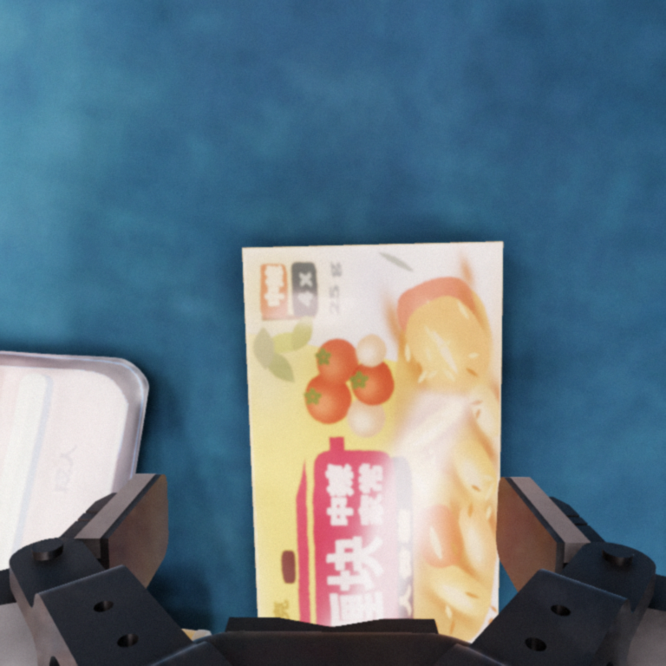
> From this vantage point, how far off is point [596, 299]? No need to be exact.
7 inches
> Distance of point [242, 85] from the lens? No need to be exact.
7 inches
> How far away does point [184, 544] sit from the point where this was shot? No need to be exact.
8 inches
> Camera-to-point [10, 281] range? No need to be exact.
7 inches
